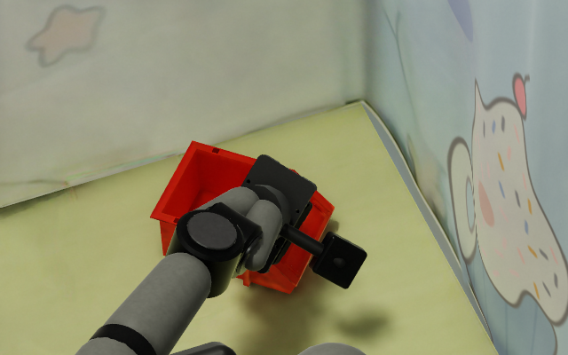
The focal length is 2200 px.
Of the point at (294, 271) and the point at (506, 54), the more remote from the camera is the point at (294, 271).
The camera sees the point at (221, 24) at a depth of 2.25 m.
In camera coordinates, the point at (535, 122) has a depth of 1.86 m.
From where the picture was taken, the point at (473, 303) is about 2.26 m away.
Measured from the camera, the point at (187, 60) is 2.27 m away.
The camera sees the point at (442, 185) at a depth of 2.29 m.
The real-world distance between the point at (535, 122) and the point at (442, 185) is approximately 0.43 m.
